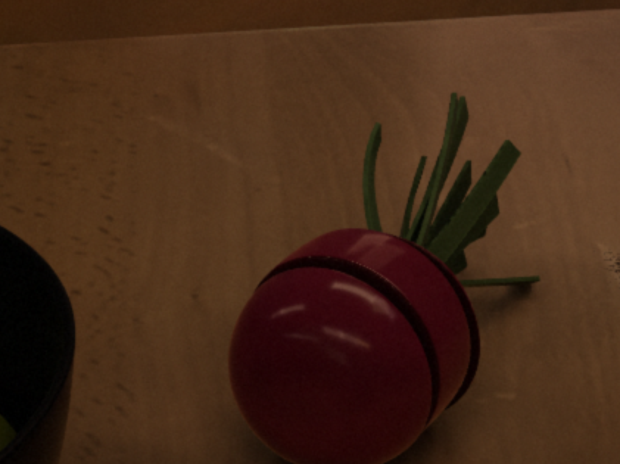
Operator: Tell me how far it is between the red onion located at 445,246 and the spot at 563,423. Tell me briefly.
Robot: roughly 2.2 inches
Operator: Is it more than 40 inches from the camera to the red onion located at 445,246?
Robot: no
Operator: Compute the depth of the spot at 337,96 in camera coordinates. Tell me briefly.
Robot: 31.2 inches from the camera.
